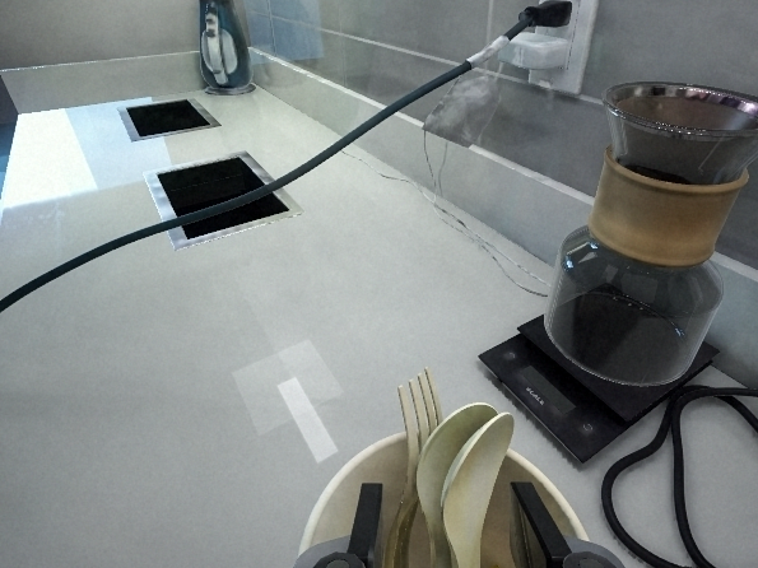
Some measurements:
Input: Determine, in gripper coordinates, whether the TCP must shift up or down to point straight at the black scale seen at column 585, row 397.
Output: down
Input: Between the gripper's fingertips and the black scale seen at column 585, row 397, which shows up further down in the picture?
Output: the gripper's fingertips
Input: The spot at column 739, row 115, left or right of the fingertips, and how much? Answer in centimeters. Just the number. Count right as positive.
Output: 22.3
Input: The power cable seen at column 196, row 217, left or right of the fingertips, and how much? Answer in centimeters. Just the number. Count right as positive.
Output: -20.3
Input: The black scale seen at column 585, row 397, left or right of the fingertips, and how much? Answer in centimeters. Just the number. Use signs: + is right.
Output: 13.6
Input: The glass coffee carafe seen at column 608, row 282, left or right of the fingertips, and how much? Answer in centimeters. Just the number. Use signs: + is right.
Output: 13.9
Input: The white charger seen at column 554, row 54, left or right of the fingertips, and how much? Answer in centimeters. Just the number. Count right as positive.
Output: 13.4
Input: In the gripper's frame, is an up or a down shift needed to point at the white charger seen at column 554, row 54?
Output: up
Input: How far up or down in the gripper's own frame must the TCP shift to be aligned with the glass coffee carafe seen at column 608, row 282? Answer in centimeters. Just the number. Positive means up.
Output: 6.4
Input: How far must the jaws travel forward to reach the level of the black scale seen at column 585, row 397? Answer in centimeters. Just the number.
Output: 23.1
